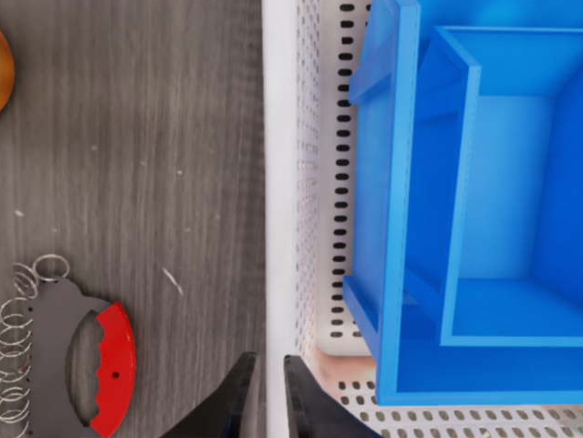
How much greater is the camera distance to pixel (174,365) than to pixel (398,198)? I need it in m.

My estimate is 0.118 m.

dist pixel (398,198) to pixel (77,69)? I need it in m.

Just about 0.231 m.

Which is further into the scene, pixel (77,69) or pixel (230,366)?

Pixel (230,366) is the farther one.

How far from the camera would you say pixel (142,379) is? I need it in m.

That's 0.286 m.

